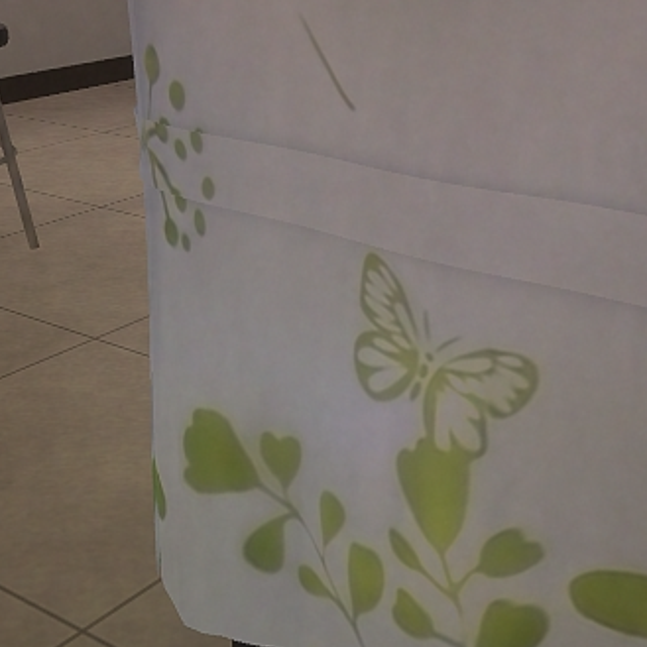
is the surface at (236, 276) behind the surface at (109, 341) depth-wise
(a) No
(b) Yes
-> (a)
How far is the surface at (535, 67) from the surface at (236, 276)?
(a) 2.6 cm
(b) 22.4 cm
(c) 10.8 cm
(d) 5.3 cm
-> (b)
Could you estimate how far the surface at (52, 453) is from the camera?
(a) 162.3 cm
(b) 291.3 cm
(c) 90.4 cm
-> (a)
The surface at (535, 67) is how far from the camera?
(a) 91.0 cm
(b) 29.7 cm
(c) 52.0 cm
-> (c)
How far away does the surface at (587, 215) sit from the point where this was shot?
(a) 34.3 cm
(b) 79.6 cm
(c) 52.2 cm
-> (c)
